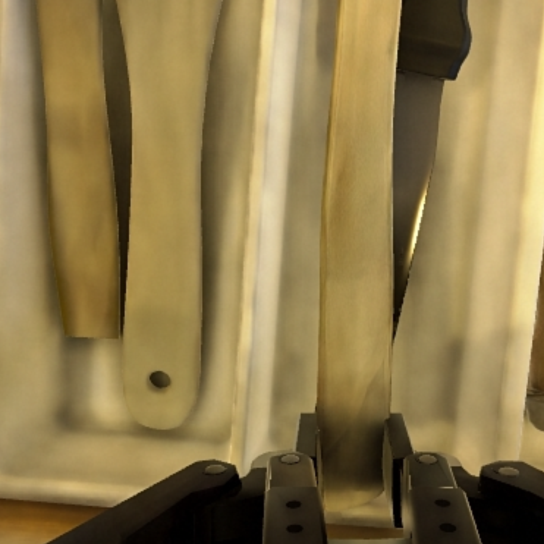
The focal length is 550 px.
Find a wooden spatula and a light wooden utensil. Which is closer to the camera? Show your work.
Wooden spatula: at (85, 302), depth ≈ 22.3 cm
Light wooden utensil: at (362, 214), depth ≈ 16.7 cm
Depths: 16.7 < 22.3
Answer: light wooden utensil
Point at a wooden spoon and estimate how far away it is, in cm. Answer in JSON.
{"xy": [156, 30], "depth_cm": 19.4}
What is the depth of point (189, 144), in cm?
20.6
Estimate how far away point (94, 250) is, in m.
0.218
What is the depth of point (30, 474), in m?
0.197
